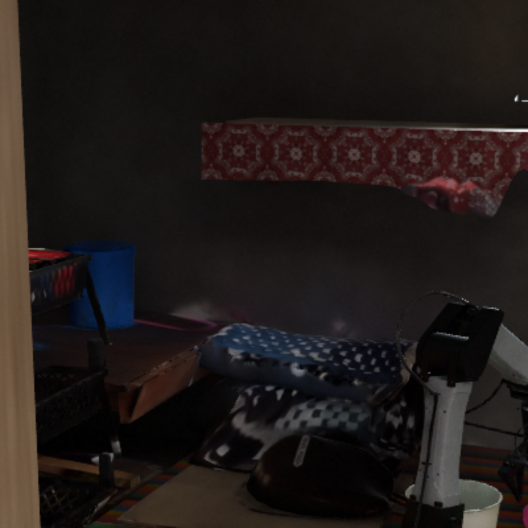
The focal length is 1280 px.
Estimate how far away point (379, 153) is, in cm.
247.6
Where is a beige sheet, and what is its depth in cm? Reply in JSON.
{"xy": [238, 511], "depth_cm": 237.7}
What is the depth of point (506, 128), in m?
2.546
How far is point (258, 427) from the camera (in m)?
2.609
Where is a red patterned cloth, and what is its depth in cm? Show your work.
Location: (458, 170)
Opposite edges: (201, 166), (513, 176)
Span in pixels = sqrt((513 - 201)^2 + (176 - 166)^2) = 312 px
Real span: about 63.0 cm
Depth = focal length * real span / span in pixels = 1280 * 63.0 / 312 = 258.5 cm
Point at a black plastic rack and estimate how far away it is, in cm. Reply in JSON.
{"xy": [69, 412], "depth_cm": 223.9}
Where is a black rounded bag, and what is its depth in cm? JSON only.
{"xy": [285, 474], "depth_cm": 236.3}
